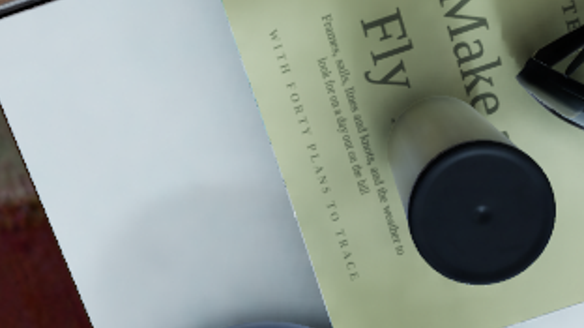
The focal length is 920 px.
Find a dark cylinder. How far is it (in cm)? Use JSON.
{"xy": [453, 169], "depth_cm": 19.2}
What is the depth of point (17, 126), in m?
0.305
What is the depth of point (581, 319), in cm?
32.2
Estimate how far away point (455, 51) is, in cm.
26.8
